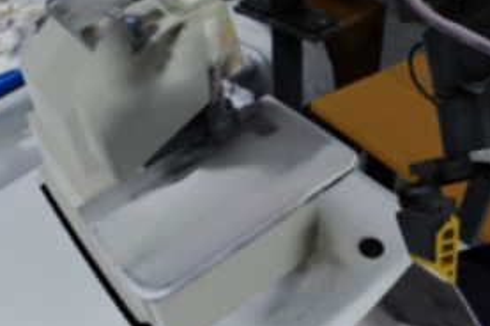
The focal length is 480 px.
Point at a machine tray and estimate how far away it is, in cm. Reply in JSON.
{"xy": [181, 215], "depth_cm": 37.3}
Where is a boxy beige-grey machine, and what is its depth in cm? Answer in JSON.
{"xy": [160, 43], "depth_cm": 31.6}
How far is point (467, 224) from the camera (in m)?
0.774
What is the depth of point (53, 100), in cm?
38.1
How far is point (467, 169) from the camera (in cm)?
33.6
